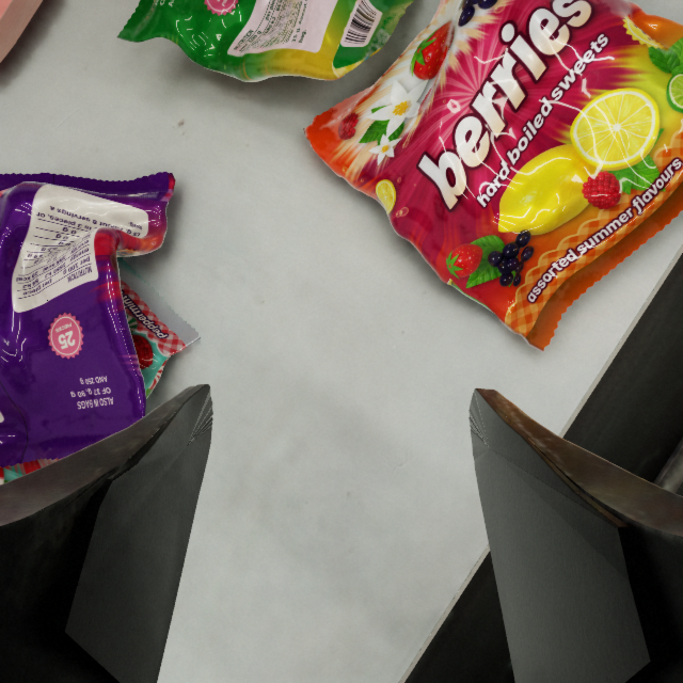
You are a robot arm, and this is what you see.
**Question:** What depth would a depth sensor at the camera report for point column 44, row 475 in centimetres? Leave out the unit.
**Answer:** 9

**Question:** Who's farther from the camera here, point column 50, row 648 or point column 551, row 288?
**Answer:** point column 551, row 288

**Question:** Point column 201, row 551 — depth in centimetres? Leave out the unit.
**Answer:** 27

